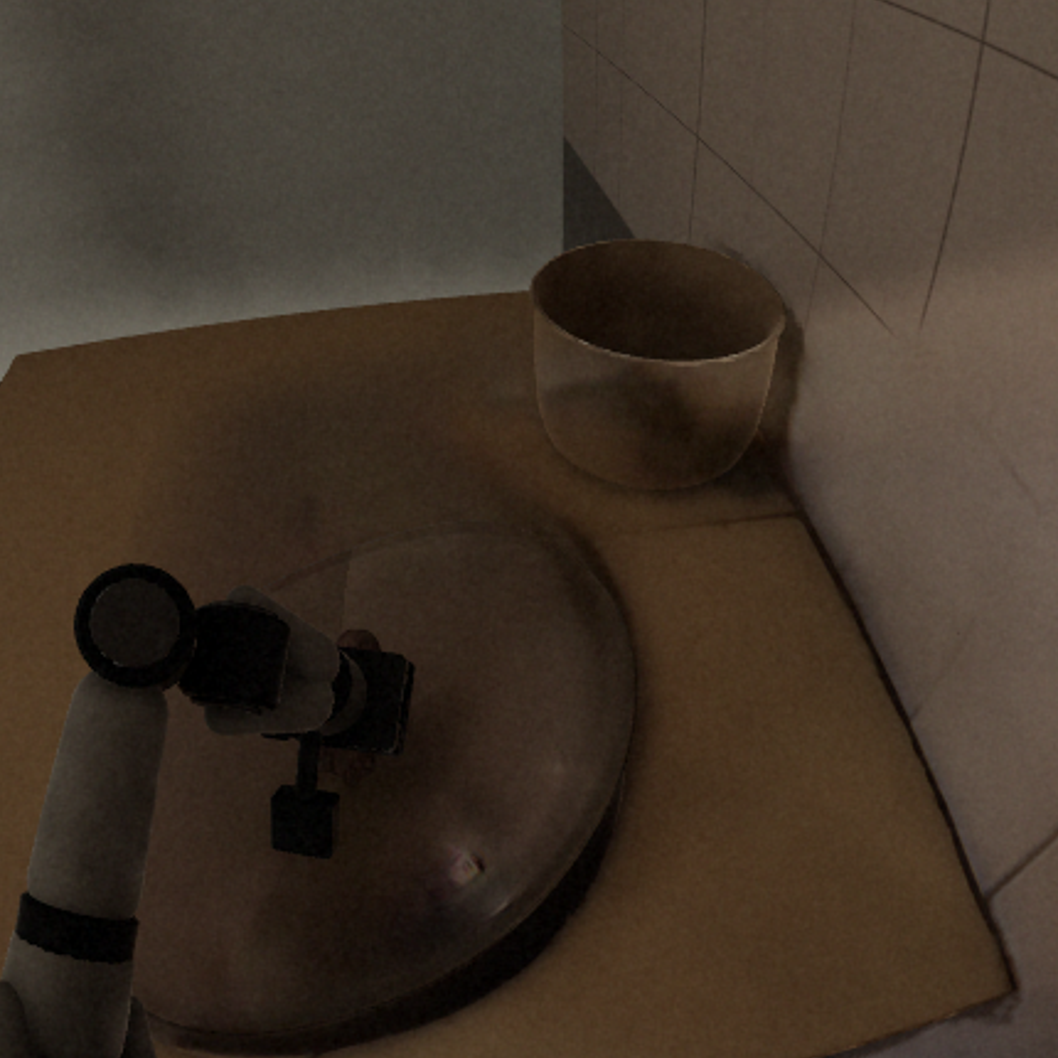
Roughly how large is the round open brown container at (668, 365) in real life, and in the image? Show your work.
Physical span ≈ 29.3 cm
Edge pixels: (533, 364), (774, 364)
Span in pixels = 774 - 533 = 241 px
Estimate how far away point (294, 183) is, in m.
2.12
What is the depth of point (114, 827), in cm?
37.4
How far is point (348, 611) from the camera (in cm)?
79.6
